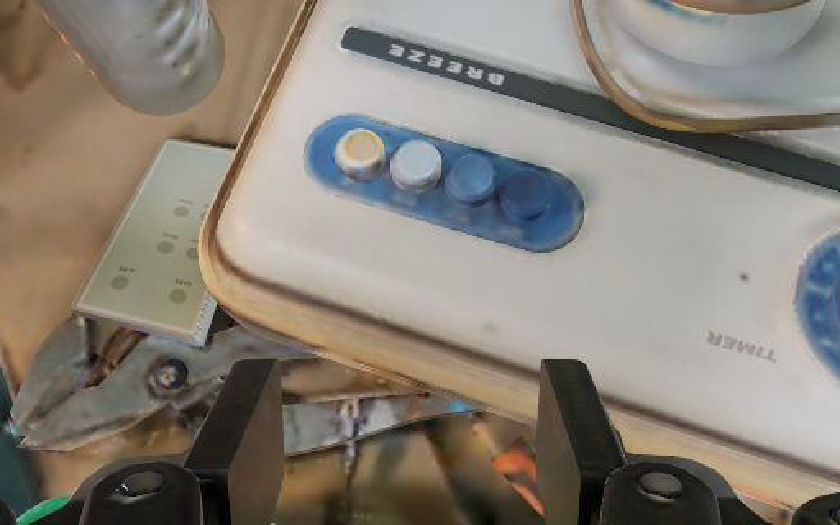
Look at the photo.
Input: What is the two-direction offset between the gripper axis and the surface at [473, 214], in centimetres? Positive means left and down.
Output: -1.9, -0.4
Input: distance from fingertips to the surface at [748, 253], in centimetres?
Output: 17.1
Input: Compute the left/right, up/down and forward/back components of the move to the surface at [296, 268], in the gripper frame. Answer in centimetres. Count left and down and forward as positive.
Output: 3.8, 1.2, 12.7
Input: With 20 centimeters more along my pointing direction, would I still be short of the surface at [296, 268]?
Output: Nope
